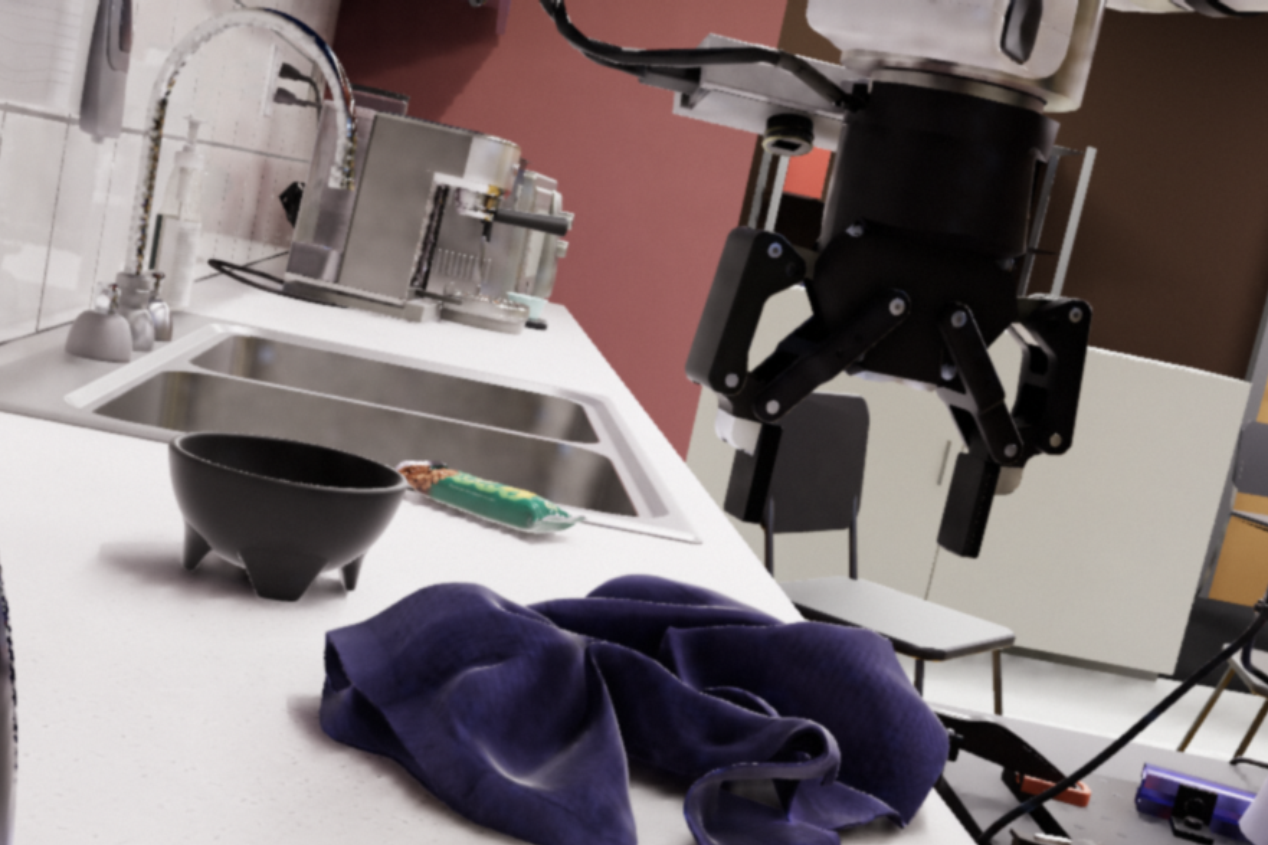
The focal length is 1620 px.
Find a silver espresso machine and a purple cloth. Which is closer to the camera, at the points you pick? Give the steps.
Silver espresso machine: at (403, 166), depth ≈ 245.2 cm
Purple cloth: at (812, 723), depth ≈ 59.9 cm
Compare the depths: 59.9 < 245.2
Closer to the camera: purple cloth
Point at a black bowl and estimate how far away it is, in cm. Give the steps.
Position in the image: (304, 510)
Edge pixels: (177, 502), (381, 536)
Apparent size = √((381 - 177)² + (536 - 502)²) = 207 px
Physical size ≈ 10.1 cm
Depth = focal length × physical size / apparent size = 1620 × 10.1 / 207 = 79.0 cm
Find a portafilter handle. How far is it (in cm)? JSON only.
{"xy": [543, 222], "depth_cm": 252.8}
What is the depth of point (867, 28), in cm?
51.3
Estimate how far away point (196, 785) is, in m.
0.549
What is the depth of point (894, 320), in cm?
57.7
